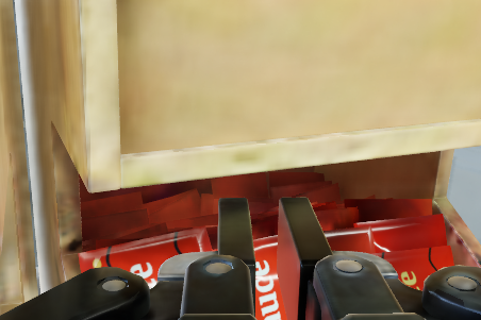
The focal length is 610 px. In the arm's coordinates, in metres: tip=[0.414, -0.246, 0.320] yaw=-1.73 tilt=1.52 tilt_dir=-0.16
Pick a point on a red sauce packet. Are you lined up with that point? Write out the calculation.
Red sauce packet: pixel (386, 237)
Going straight down, the gripper lands: below the picture
Offset right in the picture ≈ 0.059 m
Offset up in the picture ≈ 0.079 m
Picture right, in the arm's axes = (cos(yaw), sin(yaw)) = (cos(-1.73), sin(-1.73)) = (-0.159, -0.987)
Picture up, in the arm's axes = (-sin(yaw), cos(yaw)) = (0.987, -0.159)
Move = offset right × picture right + offset up × picture up = 0.059 × (-0.159, -0.987) + 0.079 × (0.987, -0.159) = (0.069, -0.071) m
Goal = tip + move = (0.414, -0.246) + (0.069, -0.071) = (0.483, -0.317) m
Length of the move = √(0.069² + (-0.071)²) = 0.099 m
Lined up (within 0.02 m)? 0.099 ≥ 0.02, so no
